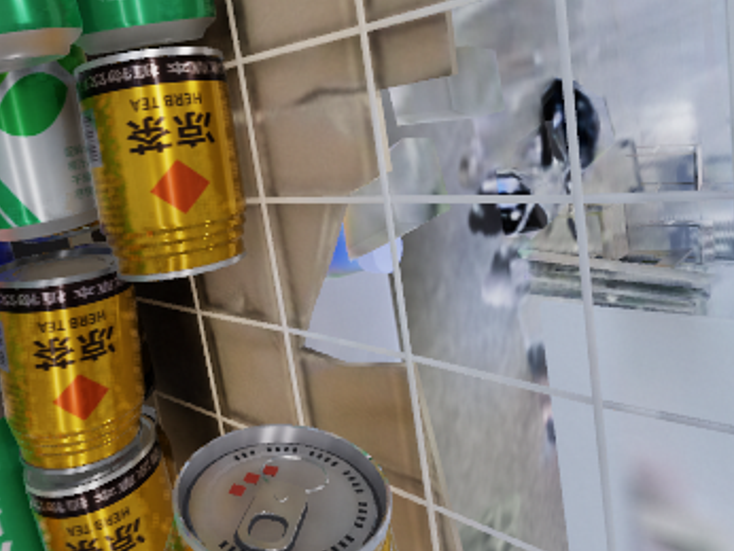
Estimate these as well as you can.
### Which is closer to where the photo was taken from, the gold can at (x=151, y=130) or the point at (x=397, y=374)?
gold can at (x=151, y=130)

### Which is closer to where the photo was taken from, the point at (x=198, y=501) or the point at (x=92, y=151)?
point at (x=198, y=501)

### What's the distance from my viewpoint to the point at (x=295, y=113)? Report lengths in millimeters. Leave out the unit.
239

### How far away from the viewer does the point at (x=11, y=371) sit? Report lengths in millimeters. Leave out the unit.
244

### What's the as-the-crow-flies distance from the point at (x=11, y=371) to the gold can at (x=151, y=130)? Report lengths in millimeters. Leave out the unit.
127

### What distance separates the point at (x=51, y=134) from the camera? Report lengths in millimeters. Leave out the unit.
224

